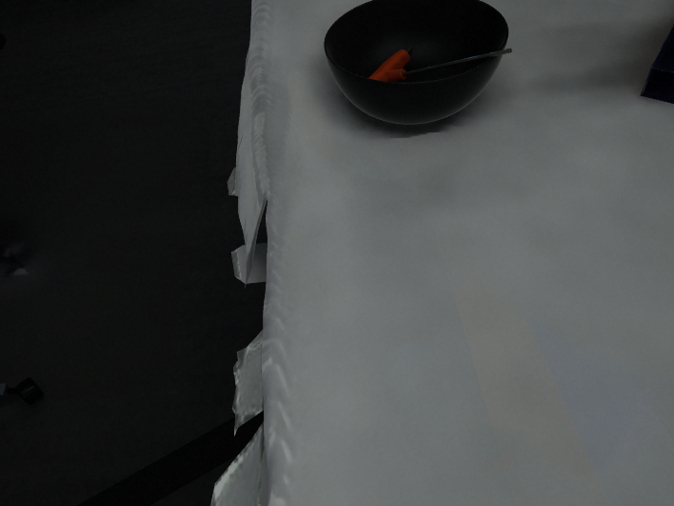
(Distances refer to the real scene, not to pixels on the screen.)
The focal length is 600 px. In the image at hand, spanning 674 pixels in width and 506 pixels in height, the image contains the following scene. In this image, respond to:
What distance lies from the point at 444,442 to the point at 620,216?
0.809ft

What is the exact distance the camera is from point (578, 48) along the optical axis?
65.6cm

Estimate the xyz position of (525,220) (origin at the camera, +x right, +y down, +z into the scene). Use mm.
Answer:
(156, -27, 514)

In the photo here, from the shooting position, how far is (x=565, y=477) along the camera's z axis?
1.258ft

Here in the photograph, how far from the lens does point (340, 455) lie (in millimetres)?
389

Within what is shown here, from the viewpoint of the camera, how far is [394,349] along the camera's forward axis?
43.9 cm

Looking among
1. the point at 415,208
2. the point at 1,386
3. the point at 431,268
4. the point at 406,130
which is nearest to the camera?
the point at 431,268

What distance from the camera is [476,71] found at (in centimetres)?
53.0

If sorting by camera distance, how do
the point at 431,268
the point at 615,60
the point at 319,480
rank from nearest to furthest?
the point at 319,480, the point at 431,268, the point at 615,60

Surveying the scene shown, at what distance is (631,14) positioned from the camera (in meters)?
0.685

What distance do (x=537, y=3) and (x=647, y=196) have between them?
0.312 metres

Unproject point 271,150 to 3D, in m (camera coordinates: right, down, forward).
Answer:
(-0.060, -0.093, 0.544)

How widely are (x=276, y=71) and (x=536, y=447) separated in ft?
1.379

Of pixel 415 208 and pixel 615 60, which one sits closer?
pixel 415 208

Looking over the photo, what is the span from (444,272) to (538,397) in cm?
11.8

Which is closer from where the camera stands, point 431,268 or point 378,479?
point 378,479

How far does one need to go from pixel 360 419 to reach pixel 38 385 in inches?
50.86

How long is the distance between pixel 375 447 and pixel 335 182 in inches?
9.32

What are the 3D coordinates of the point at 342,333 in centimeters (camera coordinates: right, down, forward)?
(0.3, 5.8, 44.0)

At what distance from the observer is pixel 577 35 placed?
0.669 m

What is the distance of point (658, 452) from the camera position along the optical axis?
0.390 m

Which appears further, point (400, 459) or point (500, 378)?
point (500, 378)

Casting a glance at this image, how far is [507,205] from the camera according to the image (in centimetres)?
52.5
